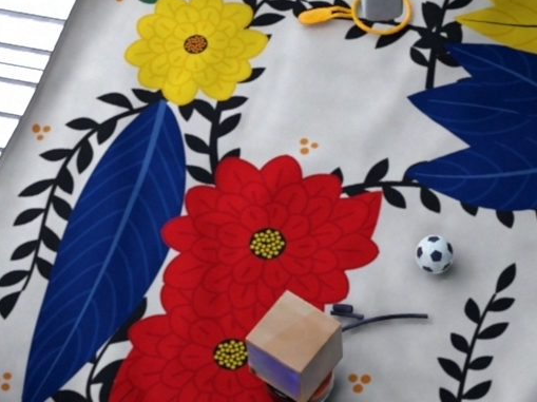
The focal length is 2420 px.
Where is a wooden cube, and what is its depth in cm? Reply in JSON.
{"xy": [296, 363], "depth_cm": 205.3}
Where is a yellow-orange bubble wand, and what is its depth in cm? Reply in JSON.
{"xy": [304, 16], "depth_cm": 238.2}
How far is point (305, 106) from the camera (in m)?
2.325
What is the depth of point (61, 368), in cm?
214.8
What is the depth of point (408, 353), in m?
2.163
